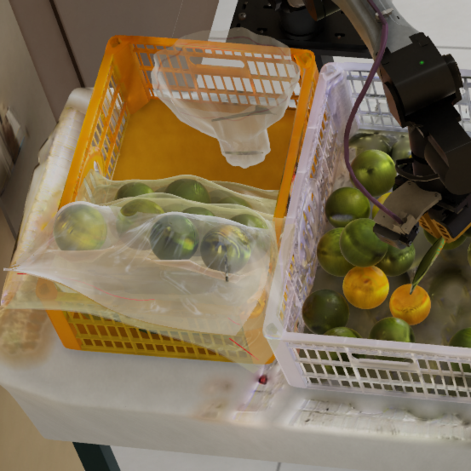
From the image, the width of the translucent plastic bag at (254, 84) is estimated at 19 centimeters.
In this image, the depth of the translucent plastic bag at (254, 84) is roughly 350 centimeters.
